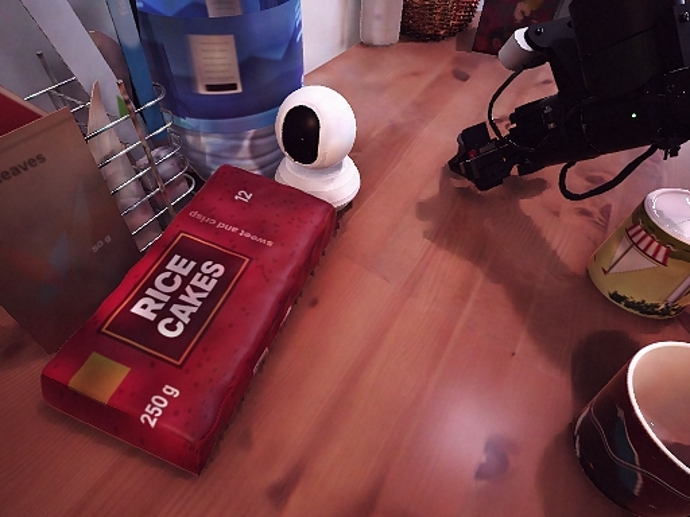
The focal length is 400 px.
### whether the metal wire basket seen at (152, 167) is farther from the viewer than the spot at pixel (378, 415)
yes

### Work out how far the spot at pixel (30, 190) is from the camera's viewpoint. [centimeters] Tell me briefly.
23.4 cm, roughly.

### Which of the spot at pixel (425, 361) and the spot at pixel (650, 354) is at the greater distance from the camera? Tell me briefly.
The spot at pixel (425, 361), I'd say.

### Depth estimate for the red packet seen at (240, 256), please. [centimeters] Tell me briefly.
Roughly 30.9 cm from the viewpoint.

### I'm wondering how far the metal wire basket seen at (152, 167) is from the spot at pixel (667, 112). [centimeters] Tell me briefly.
Looks like 37.9 cm.

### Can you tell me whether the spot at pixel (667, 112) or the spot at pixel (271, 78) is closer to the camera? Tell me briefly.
The spot at pixel (667, 112), I think.

